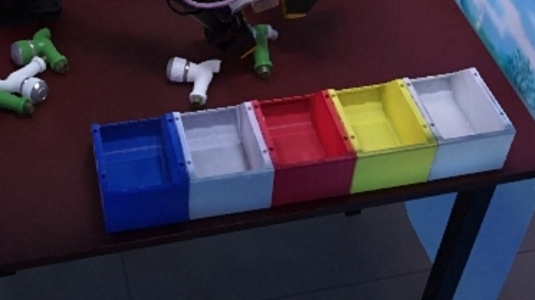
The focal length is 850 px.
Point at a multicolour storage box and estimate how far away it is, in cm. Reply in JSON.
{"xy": [261, 172], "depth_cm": 117.6}
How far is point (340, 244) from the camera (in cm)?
207.9
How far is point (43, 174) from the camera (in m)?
1.286
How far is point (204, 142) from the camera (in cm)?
132.4
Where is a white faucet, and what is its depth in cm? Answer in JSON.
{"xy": [25, 76], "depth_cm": 139.6}
